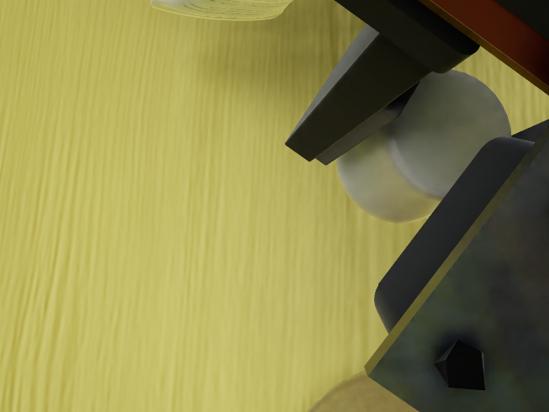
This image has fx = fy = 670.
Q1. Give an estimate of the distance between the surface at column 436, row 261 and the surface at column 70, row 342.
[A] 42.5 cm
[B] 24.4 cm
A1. B

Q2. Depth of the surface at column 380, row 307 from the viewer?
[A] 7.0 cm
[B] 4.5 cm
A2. A

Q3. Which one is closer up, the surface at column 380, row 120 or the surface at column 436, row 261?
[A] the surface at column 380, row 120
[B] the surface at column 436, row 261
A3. B

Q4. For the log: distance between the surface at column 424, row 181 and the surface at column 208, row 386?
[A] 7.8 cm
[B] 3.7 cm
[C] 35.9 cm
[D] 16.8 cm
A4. D

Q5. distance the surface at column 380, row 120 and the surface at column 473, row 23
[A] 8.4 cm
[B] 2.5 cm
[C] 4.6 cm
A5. C

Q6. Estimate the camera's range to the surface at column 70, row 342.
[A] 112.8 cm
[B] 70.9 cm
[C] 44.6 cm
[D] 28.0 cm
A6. D

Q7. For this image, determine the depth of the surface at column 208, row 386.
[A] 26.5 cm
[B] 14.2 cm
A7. A

